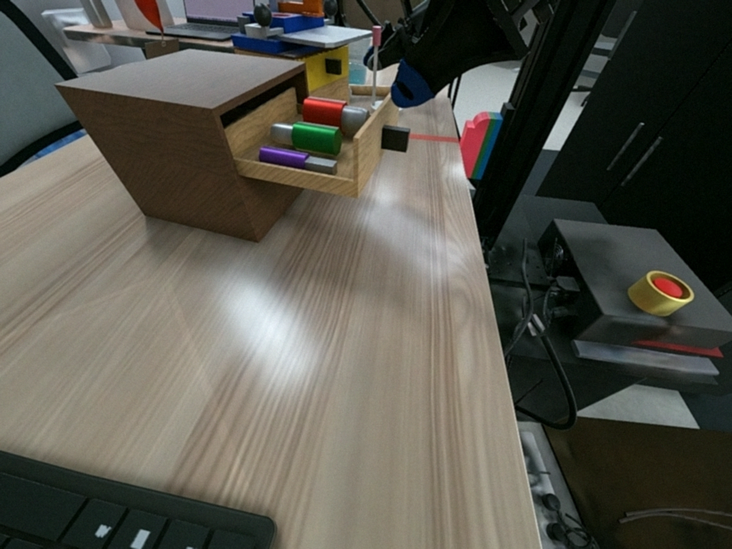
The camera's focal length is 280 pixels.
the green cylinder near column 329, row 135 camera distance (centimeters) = 24
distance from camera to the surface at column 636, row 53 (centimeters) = 88
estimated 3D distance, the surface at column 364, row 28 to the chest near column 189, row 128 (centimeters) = 144
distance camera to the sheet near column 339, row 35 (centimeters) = 37
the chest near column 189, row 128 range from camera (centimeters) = 21
